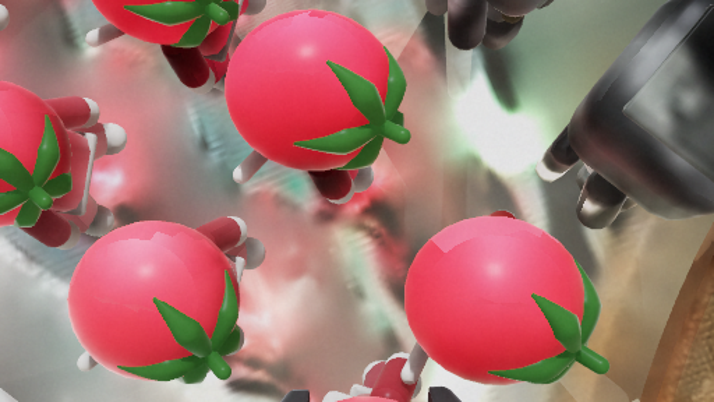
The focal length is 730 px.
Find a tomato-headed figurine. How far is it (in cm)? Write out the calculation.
Pixel: (276, 97)
Endpoints: (230, 114), (402, 100)
Size in the image = sqrt((402 - 230)^2 + (114 - 100)^2) = 173 px
Physical size ≈ 2.7 cm
Depth = focal length * physical size / size in the image = 730 * 2.7 / 173 = 11.4 cm
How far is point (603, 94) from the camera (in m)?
0.10
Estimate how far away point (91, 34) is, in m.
0.13
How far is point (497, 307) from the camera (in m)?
0.10
